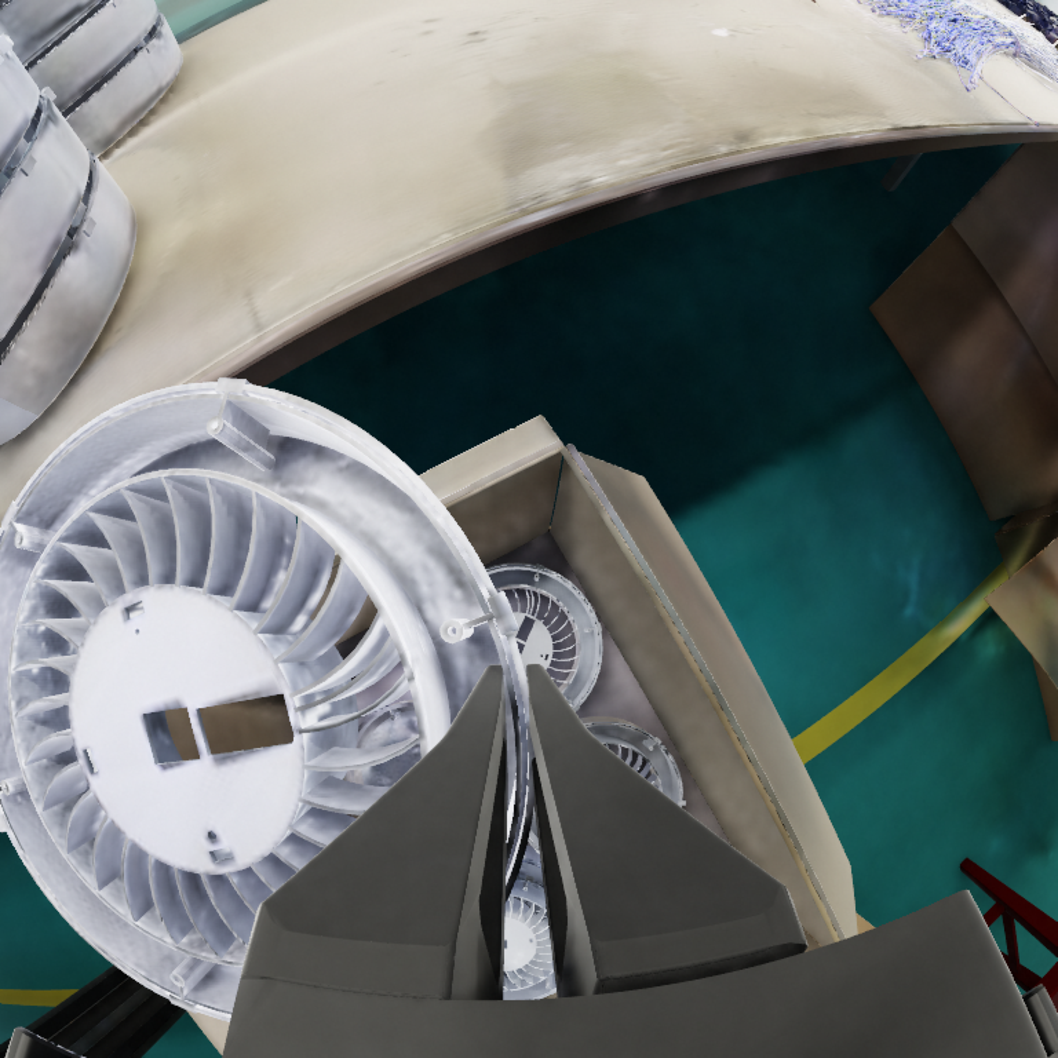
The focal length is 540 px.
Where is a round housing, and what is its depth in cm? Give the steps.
Position in the image: (587, 617)
Edges: (530, 563), (583, 702)
Apparent size = sqrt((583 - 530)^2 + (702 - 563)^2) = 149 px
Real size: about 13.9 cm
Depth = focal length * real size / apparent size = 540 * 13.9 / 149 = 50.4 cm
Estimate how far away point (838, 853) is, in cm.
36.4
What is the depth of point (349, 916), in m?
0.038
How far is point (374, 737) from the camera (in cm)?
51.4
